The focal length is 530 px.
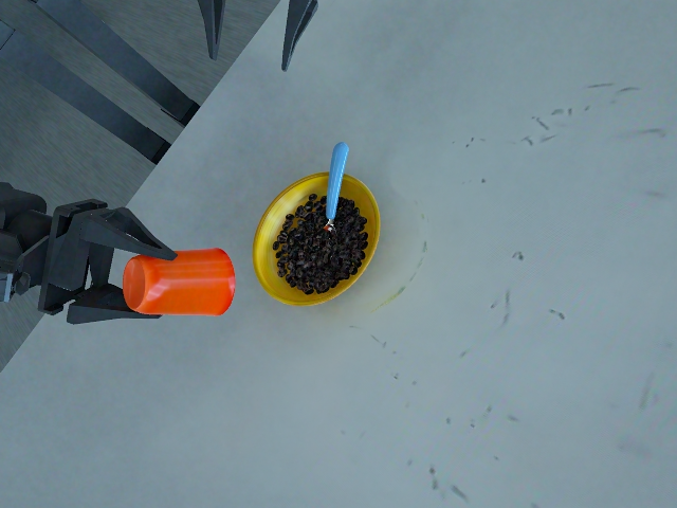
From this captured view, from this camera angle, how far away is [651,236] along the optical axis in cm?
45.2

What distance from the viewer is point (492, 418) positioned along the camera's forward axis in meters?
0.457

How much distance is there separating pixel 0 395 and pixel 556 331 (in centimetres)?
76.5

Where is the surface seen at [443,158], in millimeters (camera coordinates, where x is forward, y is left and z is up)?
(575, -115, 104)

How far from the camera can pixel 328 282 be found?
549mm

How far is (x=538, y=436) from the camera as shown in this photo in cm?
43.5

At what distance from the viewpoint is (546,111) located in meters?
0.540

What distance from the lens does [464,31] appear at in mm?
626

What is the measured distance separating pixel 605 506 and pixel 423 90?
0.454 metres

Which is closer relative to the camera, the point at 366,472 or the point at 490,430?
the point at 490,430

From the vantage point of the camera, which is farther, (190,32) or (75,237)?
(190,32)

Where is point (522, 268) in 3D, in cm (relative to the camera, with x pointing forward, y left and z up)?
(49.2, -17.1, -1.3)

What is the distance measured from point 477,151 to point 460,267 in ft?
0.426

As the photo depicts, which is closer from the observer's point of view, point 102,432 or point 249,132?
point 102,432

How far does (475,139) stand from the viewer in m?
0.566

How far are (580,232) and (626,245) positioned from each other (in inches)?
1.55

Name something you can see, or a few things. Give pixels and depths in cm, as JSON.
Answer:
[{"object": "coffee beans", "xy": [316, 258], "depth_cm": 56.8}, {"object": "spoon", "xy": [333, 180], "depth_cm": 55.9}, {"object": "yellow bowl", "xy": [268, 262], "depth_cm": 58.5}, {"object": "red cup", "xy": [160, 279], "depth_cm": 46.8}]

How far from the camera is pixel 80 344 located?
0.733 metres
